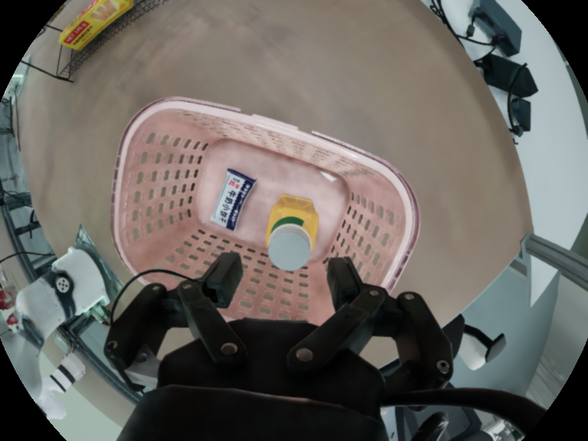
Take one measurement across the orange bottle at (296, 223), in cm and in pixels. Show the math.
Physical size ≈ 5.4 cm
Edge pixels: (268, 219), (317, 226)
Size in the image = sqrt((317 - 268)^2 + (226 - 219)^2) = 49 px
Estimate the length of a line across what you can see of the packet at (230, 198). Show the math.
Physical size ≈ 3.8 cm
Edge pixels: (220, 194), (243, 204)
Size in the image = sqrt((243 - 220)^2 + (204 - 194)^2) = 25 px
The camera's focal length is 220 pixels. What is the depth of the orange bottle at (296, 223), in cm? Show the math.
Depth = focal length * physical size / size in the image = 220 * 5.4 / 49 = 24.2 cm
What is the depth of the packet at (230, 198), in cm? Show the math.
Depth = focal length * physical size / size in the image = 220 * 3.8 / 25 = 33.4 cm
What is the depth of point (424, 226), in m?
0.35
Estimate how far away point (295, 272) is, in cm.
32.3
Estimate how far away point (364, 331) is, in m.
0.09
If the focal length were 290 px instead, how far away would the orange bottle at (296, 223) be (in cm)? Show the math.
Depth = focal length * physical size / size in the image = 290 * 5.4 / 49 = 32.0 cm
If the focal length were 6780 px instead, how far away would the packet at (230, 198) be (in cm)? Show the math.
Depth = focal length * physical size / size in the image = 6780 * 3.8 / 25 = 1030.6 cm
